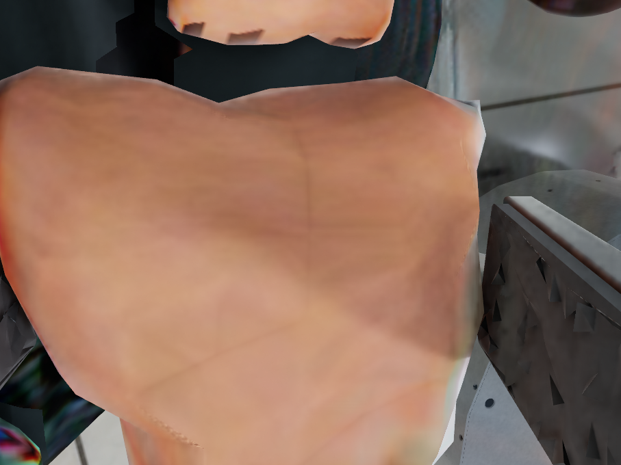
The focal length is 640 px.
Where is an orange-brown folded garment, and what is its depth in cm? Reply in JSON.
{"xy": [265, 258], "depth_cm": 7.0}
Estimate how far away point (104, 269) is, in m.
0.07
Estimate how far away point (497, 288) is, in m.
0.09
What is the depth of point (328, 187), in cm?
7.3
